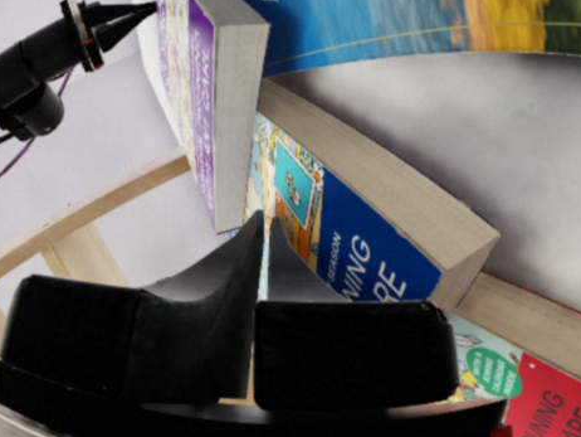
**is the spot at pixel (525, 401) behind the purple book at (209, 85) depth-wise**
no

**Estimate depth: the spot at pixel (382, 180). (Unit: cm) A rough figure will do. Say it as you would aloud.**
nine centimetres

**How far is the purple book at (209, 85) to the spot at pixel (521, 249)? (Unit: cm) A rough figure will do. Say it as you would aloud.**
thirteen centimetres

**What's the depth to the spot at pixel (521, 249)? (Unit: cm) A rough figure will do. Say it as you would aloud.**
nine centimetres

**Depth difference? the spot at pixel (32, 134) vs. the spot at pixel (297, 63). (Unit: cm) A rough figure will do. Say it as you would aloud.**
seventeen centimetres

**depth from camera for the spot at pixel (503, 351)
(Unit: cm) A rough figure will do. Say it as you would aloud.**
eight centimetres

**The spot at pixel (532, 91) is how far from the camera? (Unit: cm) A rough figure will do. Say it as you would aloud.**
six centimetres

